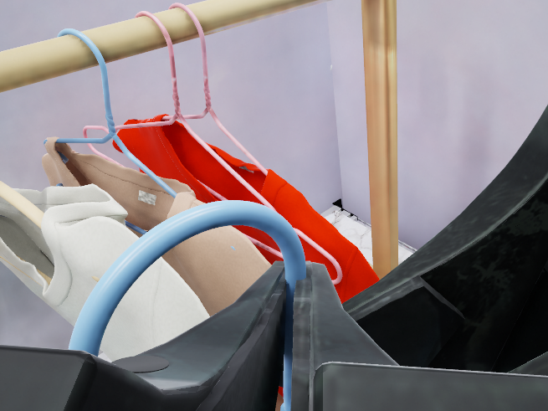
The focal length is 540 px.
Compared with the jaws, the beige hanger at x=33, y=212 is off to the left.
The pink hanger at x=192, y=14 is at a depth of 19.0 inches.
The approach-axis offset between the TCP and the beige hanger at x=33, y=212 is 7.1 inches.
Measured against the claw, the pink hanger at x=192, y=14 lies left.
